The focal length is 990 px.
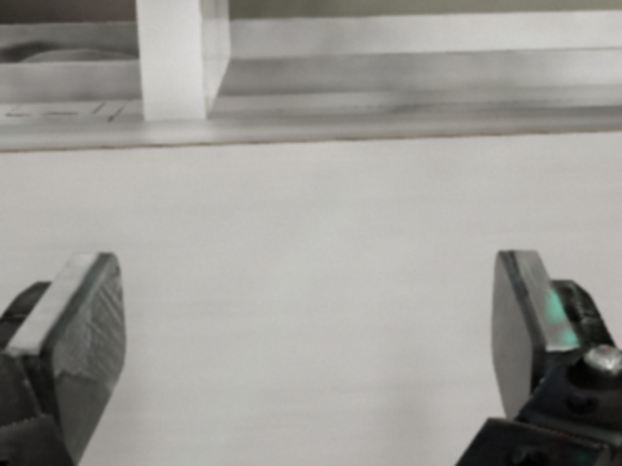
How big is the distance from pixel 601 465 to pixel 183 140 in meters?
0.163

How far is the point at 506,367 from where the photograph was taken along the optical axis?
152 mm

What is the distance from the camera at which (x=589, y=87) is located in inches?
25.82

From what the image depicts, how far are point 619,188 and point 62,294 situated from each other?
0.493 ft

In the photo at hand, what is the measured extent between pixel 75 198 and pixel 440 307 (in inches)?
3.70

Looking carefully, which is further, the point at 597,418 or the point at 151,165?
the point at 151,165

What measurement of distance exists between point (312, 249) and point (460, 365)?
0.164 feet

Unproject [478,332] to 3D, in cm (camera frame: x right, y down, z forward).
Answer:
(4.3, 2.6, 25.3)

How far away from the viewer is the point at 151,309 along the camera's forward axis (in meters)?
0.248

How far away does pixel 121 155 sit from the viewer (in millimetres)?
237

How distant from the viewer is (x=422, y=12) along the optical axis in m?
1.129

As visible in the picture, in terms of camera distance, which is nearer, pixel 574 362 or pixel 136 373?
pixel 574 362

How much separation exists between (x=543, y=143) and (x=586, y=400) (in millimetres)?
134

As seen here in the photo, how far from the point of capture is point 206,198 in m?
0.240

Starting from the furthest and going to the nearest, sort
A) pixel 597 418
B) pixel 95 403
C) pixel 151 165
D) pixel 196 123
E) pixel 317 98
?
pixel 317 98 → pixel 196 123 → pixel 151 165 → pixel 95 403 → pixel 597 418

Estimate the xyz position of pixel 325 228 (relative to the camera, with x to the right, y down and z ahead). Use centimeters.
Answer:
(0.4, -0.1, 24.4)

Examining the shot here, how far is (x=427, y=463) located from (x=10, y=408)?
16.5 cm

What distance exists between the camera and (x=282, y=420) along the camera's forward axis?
0.257 m

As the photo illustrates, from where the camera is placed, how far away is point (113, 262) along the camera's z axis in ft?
0.538

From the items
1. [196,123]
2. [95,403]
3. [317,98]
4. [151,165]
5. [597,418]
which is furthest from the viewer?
[317,98]

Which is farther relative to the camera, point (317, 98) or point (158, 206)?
point (317, 98)

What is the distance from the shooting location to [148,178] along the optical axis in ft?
0.782

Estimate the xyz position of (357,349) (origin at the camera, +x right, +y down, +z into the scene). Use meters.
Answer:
(0.012, 0.030, 0.253)
